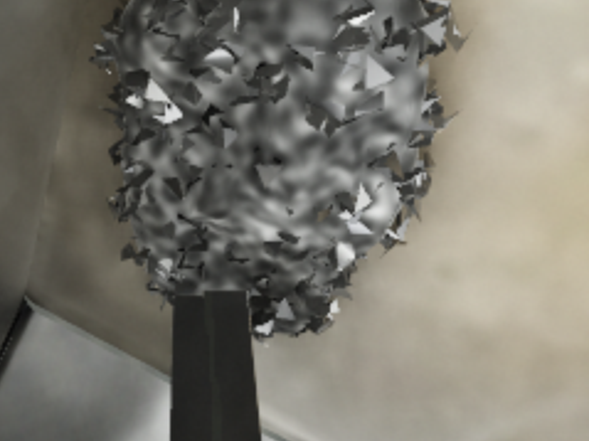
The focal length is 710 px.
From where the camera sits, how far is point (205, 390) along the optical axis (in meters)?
0.094

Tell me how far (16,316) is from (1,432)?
34 mm

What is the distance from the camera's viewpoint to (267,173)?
0.114 m

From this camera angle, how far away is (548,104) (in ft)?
0.396

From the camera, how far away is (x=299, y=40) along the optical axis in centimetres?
10.2

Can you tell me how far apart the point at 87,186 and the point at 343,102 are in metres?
0.074

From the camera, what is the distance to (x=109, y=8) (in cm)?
12.6

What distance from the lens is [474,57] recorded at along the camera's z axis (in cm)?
11.8

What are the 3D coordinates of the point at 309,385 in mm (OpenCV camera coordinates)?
(2, 39, 178)

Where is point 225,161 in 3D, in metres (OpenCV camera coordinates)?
(-0.012, -0.010, 0.120)

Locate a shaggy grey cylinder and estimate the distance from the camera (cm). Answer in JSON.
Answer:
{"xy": [247, 168], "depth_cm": 11.9}

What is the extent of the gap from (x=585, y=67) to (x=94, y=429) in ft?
0.493

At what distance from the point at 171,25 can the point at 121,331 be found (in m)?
0.103

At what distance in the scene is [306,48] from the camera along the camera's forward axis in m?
0.099

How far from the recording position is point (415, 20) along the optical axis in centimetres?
10.2
